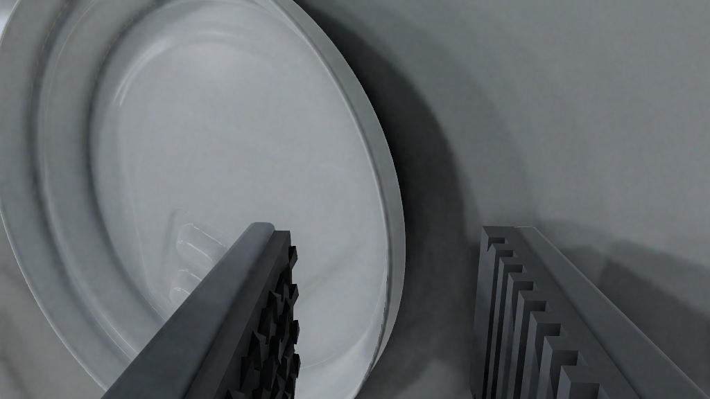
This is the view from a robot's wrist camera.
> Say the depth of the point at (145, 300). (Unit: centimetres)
12.8 centimetres
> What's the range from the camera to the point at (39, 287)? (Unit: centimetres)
11.7 centimetres
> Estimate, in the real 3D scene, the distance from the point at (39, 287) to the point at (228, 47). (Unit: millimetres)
71 millimetres
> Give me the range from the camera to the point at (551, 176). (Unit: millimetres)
77 millimetres
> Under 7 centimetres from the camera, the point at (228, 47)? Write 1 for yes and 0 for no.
0
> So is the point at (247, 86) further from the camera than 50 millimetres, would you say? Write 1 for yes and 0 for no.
1
